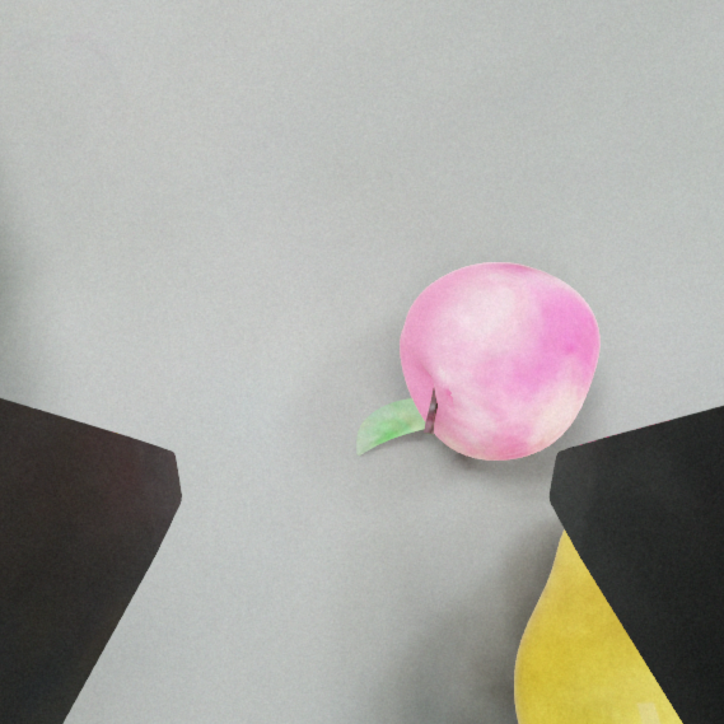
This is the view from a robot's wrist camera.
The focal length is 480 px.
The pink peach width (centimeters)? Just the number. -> 6.6
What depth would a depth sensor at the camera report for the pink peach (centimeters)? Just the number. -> 15.2
